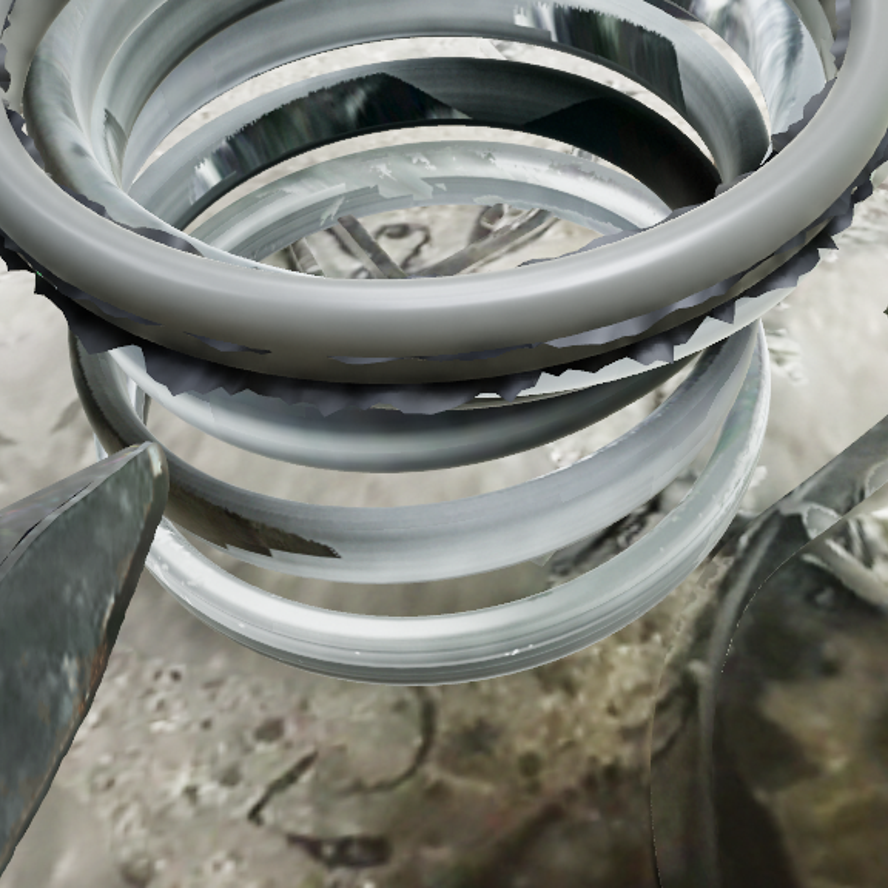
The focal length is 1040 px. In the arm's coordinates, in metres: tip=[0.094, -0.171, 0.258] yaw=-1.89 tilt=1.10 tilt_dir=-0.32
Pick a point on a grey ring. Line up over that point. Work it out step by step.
Grey ring: at (306, 543)
Going straight down, the gripper lands at: (563, 873)
Offset right in the image ≈ -0.073 m
Offset up in the image ≈ 0.084 m
Image right, in the arm's axes = (cos(yaw), sin(yaw)) = (cos(-1.89), sin(-1.89)) = (-0.314, -0.949)
Image up, in the arm's axes = (-sin(yaw), cos(yaw)) = (0.949, -0.314)
Move = offset right * image right + offset up * image up = -0.073 * (-0.314, -0.949) + 0.084 * (0.949, -0.314) = (0.103, 0.043) m
Target = tip + move = (0.094, -0.171) + (0.103, 0.043) = (0.197, -0.128) m
Length of the move = sqrt(0.103^2 + 0.043^2) = 0.112 m
Lined up already (within 0.02 m)? 0.112 >= 0.02, so no
